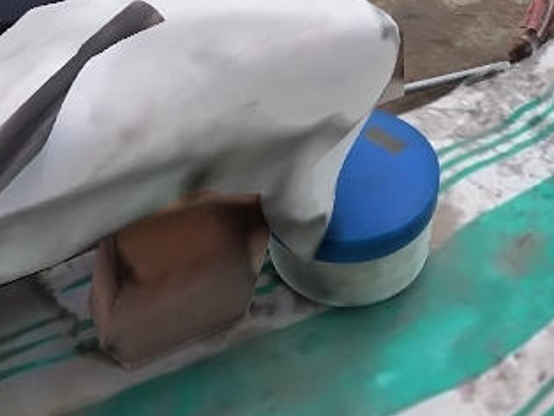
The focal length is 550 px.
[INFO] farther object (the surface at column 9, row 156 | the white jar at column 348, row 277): The white jar at column 348, row 277.
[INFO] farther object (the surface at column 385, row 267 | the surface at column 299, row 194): The surface at column 385, row 267.
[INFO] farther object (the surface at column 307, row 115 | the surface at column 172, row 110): The surface at column 307, row 115.
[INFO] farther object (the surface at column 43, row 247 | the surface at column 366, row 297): The surface at column 366, row 297.
